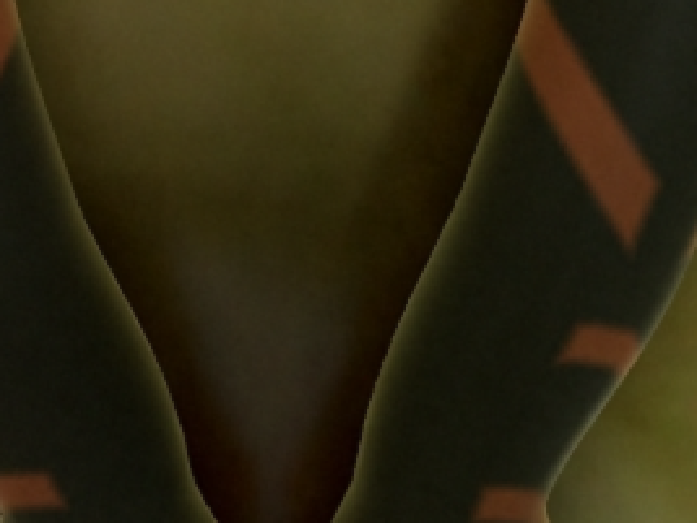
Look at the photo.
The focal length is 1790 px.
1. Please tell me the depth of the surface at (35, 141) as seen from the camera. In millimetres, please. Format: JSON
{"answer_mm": 109}
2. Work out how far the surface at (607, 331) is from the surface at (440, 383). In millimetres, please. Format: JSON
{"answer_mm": 11}
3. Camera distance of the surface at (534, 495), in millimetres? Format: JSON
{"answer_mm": 119}
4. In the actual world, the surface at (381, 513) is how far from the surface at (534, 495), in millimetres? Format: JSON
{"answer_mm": 10}
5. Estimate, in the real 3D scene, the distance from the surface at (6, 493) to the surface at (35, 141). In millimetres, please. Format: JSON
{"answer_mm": 24}
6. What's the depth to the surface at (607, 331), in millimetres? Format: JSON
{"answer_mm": 112}
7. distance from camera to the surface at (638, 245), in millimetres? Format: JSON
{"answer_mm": 109}
